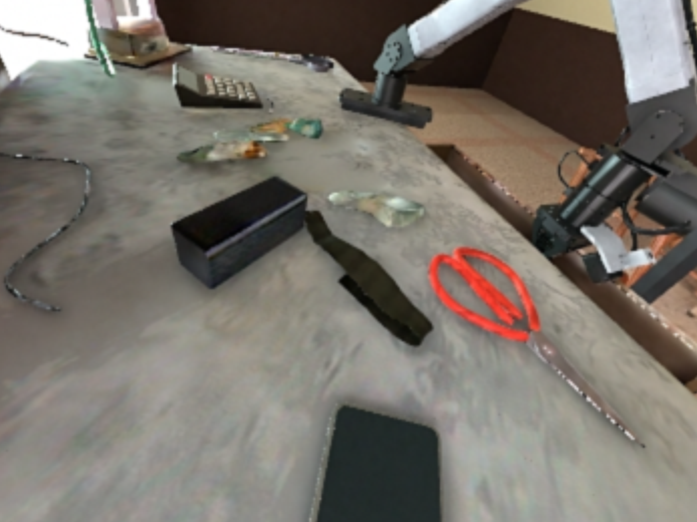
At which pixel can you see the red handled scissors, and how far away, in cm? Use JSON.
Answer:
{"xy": [545, 350], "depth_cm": 30.0}

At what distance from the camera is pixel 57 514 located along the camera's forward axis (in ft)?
0.622

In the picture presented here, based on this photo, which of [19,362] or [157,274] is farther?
[157,274]

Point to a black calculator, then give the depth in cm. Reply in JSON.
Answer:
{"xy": [215, 93], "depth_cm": 54.9}

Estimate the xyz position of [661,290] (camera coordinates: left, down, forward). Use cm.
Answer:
(-81.5, 6.2, 84.8)

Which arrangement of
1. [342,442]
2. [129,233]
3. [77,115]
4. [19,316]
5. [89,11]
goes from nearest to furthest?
[342,442] → [19,316] → [129,233] → [89,11] → [77,115]

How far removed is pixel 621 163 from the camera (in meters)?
0.389

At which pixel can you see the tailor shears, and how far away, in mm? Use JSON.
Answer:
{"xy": [308, 59], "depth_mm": 815}

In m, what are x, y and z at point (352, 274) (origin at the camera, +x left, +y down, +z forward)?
(-0.004, 0.007, 0.311)

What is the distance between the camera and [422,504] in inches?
8.20

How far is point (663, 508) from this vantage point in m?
0.241

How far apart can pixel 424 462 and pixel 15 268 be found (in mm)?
352

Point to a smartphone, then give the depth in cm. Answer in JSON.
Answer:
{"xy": [368, 472], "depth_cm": 21.4}

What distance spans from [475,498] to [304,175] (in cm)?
37.9

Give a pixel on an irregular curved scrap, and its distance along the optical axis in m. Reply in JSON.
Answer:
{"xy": [360, 201], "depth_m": 0.403}

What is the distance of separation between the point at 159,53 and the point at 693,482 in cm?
98.7

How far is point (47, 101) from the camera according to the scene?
47.0cm

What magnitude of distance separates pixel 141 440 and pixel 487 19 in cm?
62.4

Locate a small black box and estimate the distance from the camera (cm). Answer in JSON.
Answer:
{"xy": [278, 213], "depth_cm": 30.9}

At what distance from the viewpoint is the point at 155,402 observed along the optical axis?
0.757 ft

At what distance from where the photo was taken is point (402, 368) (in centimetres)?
27.7

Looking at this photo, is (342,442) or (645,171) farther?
(645,171)

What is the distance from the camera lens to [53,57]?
23.06 inches
